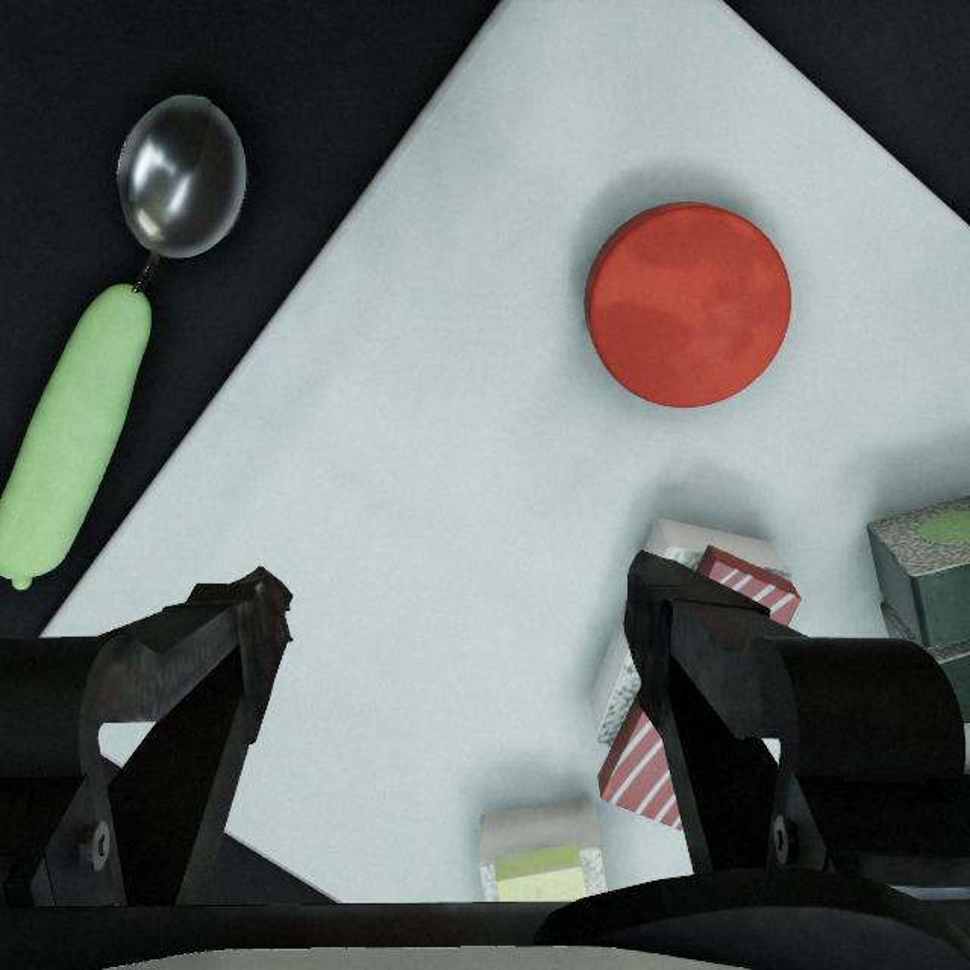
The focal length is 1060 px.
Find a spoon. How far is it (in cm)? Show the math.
Location: (43, 510)
Endpoints: (46, 572), (209, 100)
Apparent size = sqrt((209 - 46)^2 + (572 - 100)^2) = 499 px
Real size ≈ 13.4 cm
Distance = focal length * real size / apparent size = 1060 * 13.4 / 499 = 28.5 cm
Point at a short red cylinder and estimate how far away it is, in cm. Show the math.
Location: (708, 334)
Endpoints: (583, 304), (790, 304)
Apparent size = 790 - 583 = 207 px
Real size ≈ 5.1 cm
Distance = focal length * real size / apparent size = 1060 * 5.1 / 207 = 26.1 cm
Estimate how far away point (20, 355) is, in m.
0.29
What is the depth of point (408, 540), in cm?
30.2
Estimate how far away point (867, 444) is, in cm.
29.2
